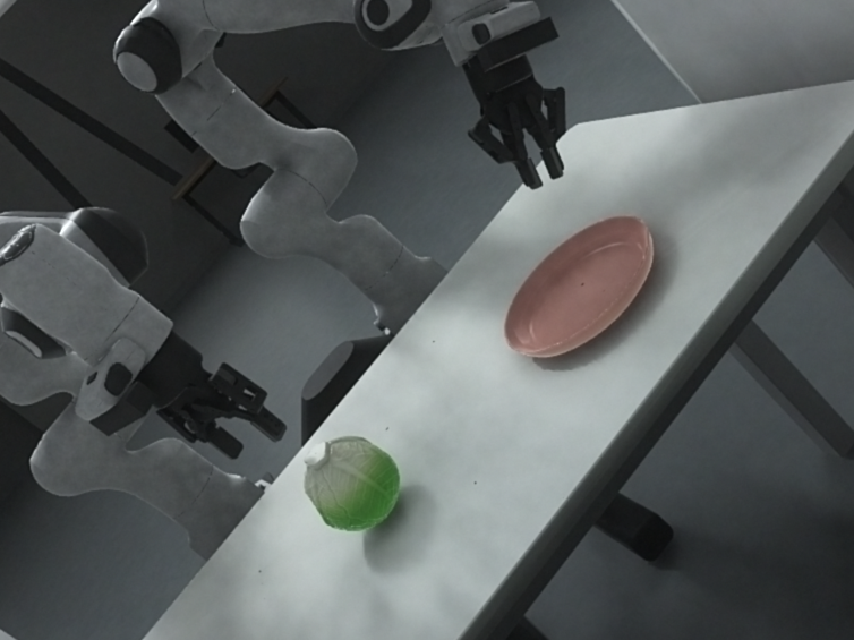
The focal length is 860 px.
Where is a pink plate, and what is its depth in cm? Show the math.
Position in the image: (585, 290)
Edges: (518, 350), (644, 224)
Apparent span = sqrt((644 - 518)^2 + (350 - 224)^2) = 178 px
True span ≈ 19.7 cm
Depth = focal length * true span / apparent span = 860 * 19.7 / 178 = 95.2 cm
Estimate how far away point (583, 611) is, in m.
1.721
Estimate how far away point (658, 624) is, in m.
1.563
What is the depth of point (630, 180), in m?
1.106
